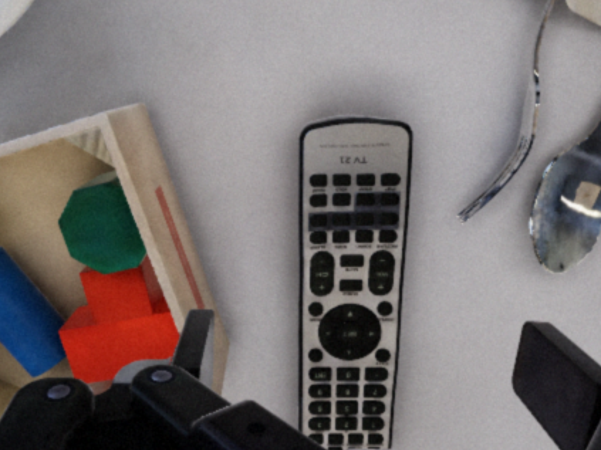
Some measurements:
Distance from camera to the blue cylinder @ column 16, row 310: does it exceed 10 cm? Yes or no? -> yes
Compute the norm of the vector from point column 273, row 293 to the blue cylinder @ column 16, row 310. Tell me briefly. -> Roughly 12.4 cm.
What depth does the camera see the silverware fork @ column 512, row 166 at? Tell me briefly. -> 26.5 cm from the camera.
Depth to the silverware spoon @ column 588, row 176, please. Tell me briefly. -> The depth is 27.6 cm.
Has point column 417, row 429 got more than 20 cm of space between it and the camera? Yes or no? -> yes
